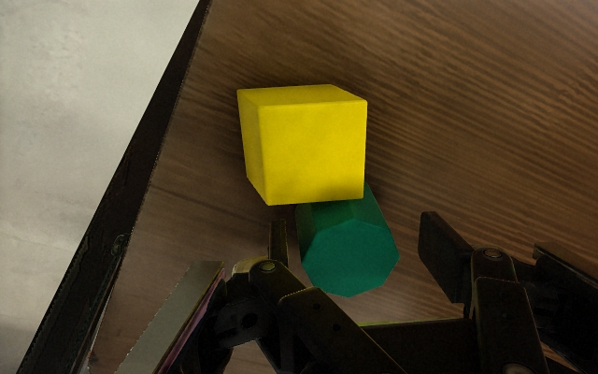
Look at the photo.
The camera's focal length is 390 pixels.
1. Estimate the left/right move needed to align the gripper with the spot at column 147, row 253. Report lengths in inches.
About 3.9 inches left, I think.
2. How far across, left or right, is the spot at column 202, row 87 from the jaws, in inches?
Probably 2.4 inches left.
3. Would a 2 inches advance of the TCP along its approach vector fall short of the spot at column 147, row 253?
No.
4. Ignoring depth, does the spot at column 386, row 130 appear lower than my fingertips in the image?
No.
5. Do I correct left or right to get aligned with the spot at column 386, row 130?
Easy: right.
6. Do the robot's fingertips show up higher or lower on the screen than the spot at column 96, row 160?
The robot's fingertips are lower in the 2D image.
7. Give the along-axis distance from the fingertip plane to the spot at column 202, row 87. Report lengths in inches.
Still 0.3 inches.
